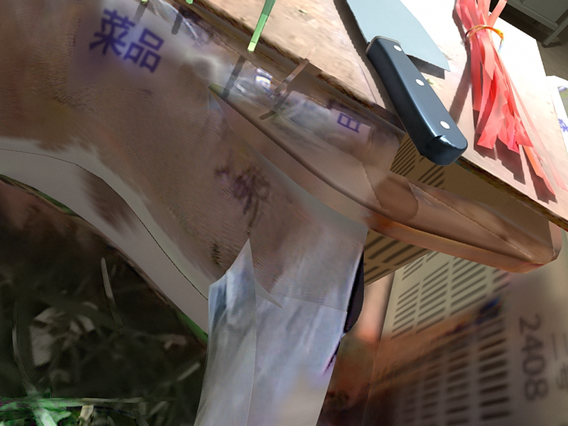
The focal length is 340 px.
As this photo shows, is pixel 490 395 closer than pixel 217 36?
No

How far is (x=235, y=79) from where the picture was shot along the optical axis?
22.8 cm

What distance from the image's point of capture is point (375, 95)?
0.762 feet

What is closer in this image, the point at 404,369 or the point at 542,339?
the point at 542,339

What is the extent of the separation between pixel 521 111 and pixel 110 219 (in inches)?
16.57

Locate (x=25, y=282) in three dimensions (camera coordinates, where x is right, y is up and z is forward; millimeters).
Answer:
(-305, -82, 405)

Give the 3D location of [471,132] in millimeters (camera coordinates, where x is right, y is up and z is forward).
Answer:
(137, 59, 251)

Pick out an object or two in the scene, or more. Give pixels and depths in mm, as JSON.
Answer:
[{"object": "steel cleaver", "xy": [394, 30], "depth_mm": 294}]

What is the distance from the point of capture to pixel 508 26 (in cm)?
49.3

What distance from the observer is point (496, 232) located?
23.8 cm

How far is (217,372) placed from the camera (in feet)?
0.781

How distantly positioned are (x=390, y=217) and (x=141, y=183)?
194mm

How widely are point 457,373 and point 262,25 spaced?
0.378m

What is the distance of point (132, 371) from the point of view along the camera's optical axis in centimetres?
37.6

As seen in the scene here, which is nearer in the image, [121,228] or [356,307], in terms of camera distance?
[356,307]

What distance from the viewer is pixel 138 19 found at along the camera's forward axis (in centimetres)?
22.1

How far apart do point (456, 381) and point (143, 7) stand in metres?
0.431

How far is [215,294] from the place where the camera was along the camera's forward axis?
10.21 inches
